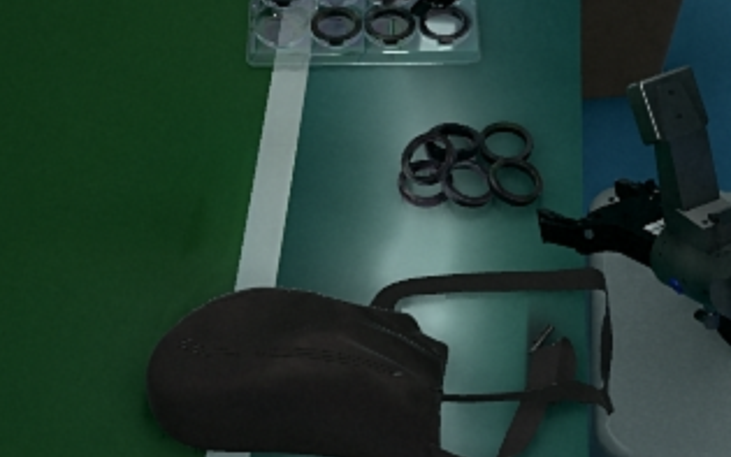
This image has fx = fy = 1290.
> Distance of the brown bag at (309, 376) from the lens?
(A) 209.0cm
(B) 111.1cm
(B)
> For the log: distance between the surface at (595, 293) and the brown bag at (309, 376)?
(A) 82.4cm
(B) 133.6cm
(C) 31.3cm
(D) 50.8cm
(A)
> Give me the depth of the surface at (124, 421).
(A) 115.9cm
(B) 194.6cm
(A)
